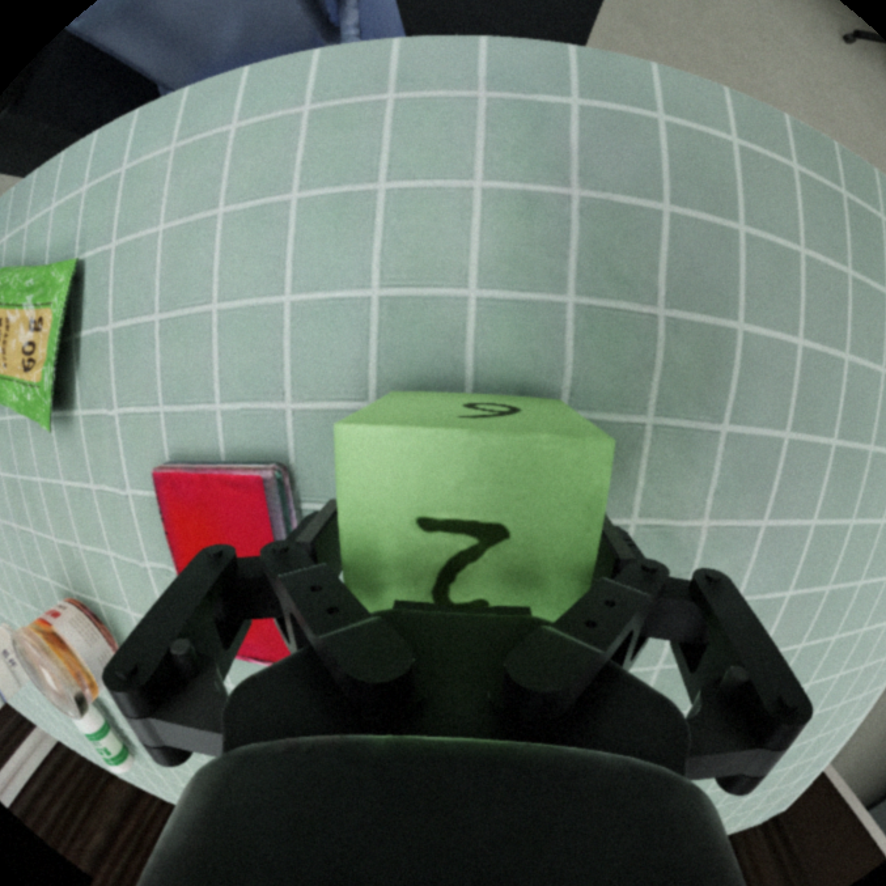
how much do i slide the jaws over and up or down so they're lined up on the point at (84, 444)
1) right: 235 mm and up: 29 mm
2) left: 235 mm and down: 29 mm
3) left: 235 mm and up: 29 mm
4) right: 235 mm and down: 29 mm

3)

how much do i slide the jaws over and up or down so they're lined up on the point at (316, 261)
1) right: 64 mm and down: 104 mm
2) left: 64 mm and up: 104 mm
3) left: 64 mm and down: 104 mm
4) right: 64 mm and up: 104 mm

2)

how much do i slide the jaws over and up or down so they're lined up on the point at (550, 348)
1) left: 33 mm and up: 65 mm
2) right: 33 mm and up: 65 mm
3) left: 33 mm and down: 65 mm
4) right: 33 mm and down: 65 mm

2)

